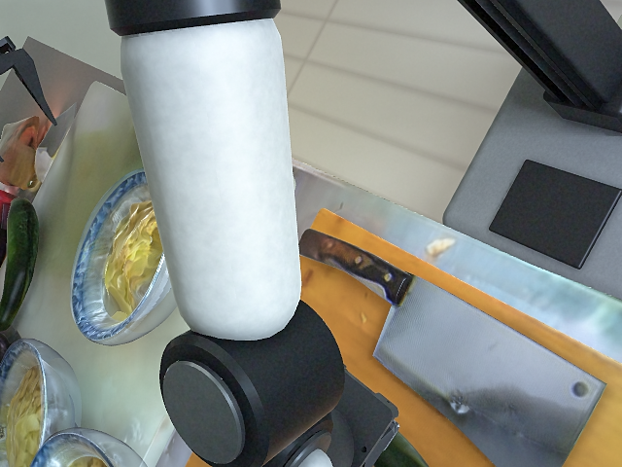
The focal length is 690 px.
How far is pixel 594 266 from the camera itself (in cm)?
113.4

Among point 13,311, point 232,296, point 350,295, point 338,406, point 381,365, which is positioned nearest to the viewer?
point 232,296

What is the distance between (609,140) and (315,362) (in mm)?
1056

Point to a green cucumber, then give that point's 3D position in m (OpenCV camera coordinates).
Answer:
(17, 269), at (-0.476, 0.057, 1.123)

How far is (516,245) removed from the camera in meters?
1.248

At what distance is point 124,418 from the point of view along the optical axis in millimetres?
824

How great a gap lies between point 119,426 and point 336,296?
1.151 feet

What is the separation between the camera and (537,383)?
48.2 centimetres

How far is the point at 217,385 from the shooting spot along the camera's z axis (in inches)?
10.56

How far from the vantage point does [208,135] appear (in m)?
0.244

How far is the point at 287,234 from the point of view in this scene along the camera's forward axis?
272 mm

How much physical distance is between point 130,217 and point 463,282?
1.528 feet

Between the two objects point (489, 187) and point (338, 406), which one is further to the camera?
point (489, 187)

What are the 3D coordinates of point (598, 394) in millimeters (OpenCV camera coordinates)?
(188, 105, 453)

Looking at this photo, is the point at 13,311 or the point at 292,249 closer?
the point at 292,249

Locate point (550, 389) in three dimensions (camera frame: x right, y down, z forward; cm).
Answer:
(16.4, 10.7, 47.5)

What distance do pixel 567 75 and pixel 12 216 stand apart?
935 millimetres

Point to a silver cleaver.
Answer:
(522, 427)

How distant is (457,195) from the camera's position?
1379mm
